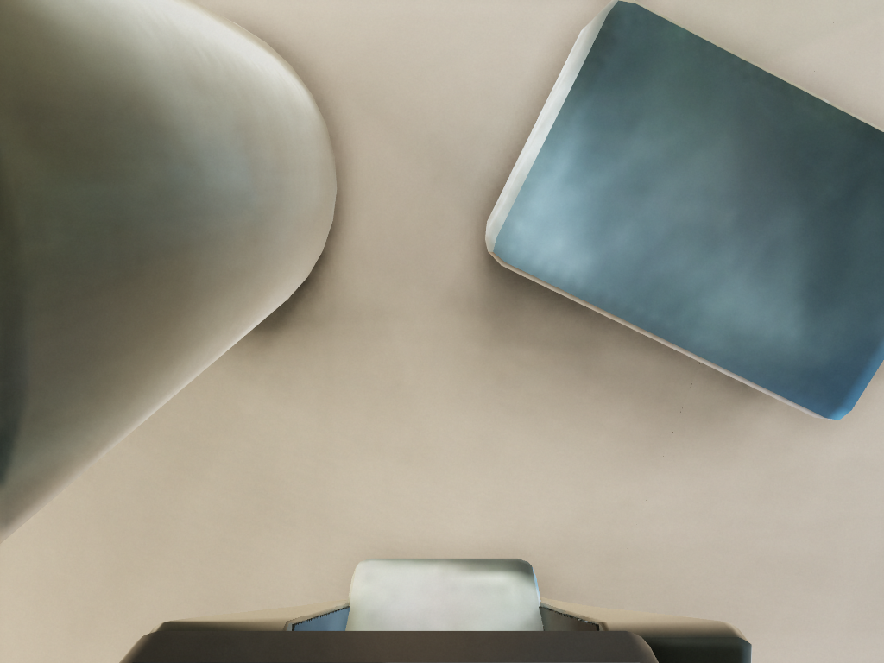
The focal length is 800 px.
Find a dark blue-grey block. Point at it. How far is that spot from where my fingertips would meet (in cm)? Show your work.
Where the fingertips would meet: at (443, 626), depth: about 17.9 cm
Dark blue-grey block: at (717, 209), depth: about 15.0 cm
Ahead = object depth - fingertip depth = 15.0 - 17.9 = -2.9 cm
Right of the fingertips: about 5.2 cm
Down from the fingertips: about -8.9 cm
Distance = sqrt(ahead^2 + right^2 + down^2) = sqrt((-2.9)^2 + 5.2^2 + (-8.9)^2) = 10.7 cm
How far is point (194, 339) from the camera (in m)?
0.096
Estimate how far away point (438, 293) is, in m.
0.189
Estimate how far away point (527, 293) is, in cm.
18.8
